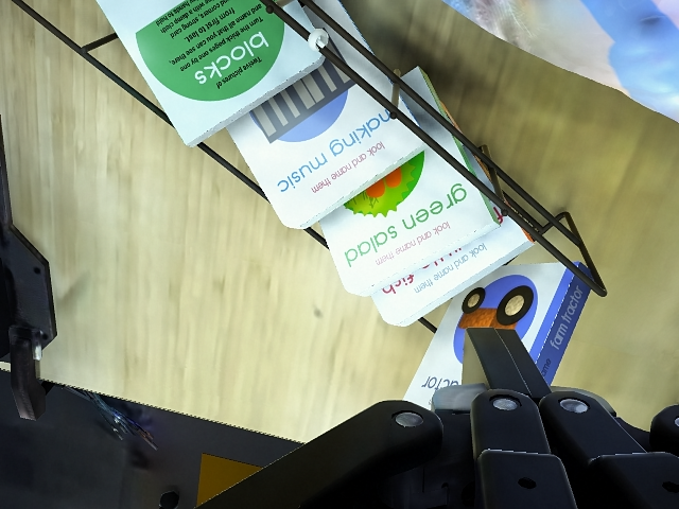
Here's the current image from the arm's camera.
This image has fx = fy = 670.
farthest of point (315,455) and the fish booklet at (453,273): fish booklet at (453,273)
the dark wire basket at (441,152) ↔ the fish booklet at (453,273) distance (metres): 0.08
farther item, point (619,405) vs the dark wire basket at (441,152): point (619,405)
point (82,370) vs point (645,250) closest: point (645,250)
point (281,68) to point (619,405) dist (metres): 0.33
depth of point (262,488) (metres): 0.10
